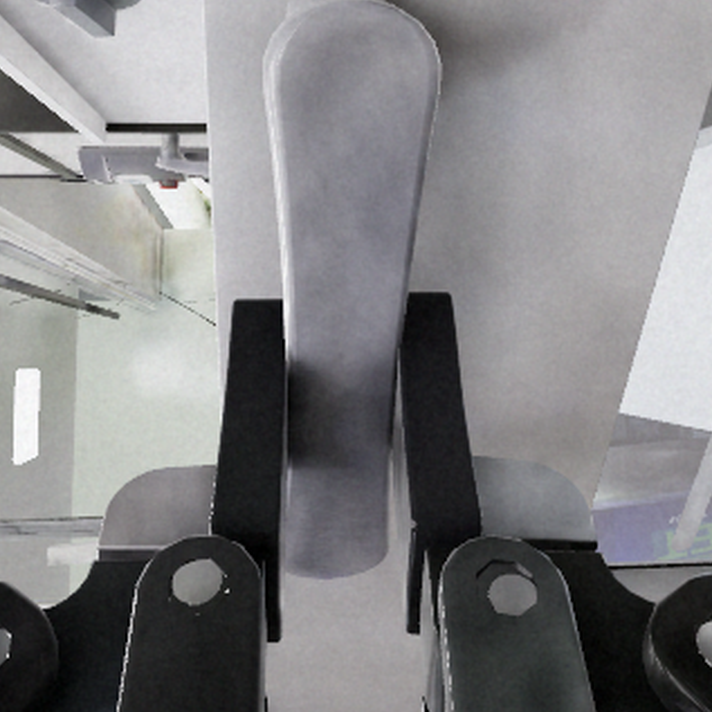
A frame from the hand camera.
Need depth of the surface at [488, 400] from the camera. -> 16.6 cm
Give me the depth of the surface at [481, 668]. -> 8.3 cm
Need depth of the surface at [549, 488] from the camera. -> 10.2 cm
